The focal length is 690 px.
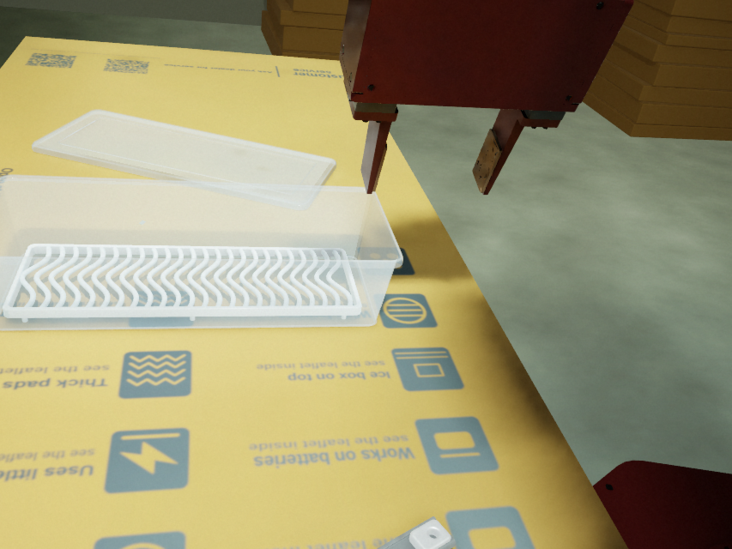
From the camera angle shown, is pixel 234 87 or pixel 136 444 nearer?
pixel 136 444

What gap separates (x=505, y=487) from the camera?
0.402 meters

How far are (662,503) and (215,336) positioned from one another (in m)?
0.960

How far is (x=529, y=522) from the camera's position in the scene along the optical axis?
38.3 cm

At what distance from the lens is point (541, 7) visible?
35.4 centimetres

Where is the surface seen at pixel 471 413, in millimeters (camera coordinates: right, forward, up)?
(69, 452, -91)

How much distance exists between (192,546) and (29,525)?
0.267ft

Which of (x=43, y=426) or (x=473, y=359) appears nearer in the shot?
(x=43, y=426)

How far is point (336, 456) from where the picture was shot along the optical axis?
1.333 ft

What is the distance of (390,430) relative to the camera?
1.410 feet

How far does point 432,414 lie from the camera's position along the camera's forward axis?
1.464ft

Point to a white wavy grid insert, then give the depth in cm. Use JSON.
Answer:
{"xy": [164, 249], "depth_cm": 55.0}

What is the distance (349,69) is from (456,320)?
9.13 inches

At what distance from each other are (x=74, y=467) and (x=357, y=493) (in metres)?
0.155

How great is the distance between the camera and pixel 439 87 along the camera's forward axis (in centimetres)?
38.4

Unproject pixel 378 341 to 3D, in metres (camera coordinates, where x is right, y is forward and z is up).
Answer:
(0.009, 0.503, -0.049)

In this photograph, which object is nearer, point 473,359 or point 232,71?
point 473,359

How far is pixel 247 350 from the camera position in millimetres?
477
